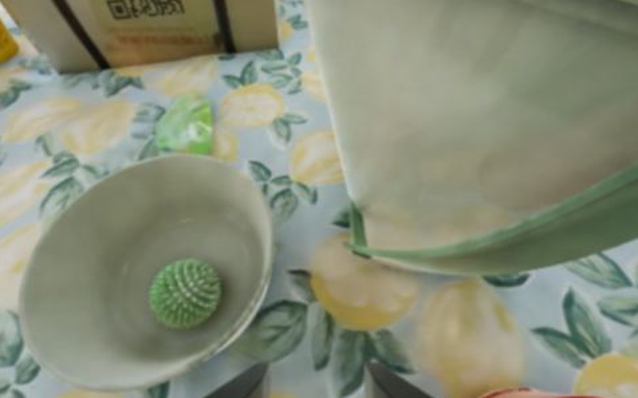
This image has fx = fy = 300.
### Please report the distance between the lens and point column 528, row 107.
7.9 cm

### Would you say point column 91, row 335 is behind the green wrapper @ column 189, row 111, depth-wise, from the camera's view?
No

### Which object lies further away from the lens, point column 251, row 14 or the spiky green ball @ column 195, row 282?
Point column 251, row 14

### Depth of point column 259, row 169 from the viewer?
28.8 cm

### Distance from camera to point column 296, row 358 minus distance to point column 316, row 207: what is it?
-6.2 cm

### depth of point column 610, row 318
21.4 cm

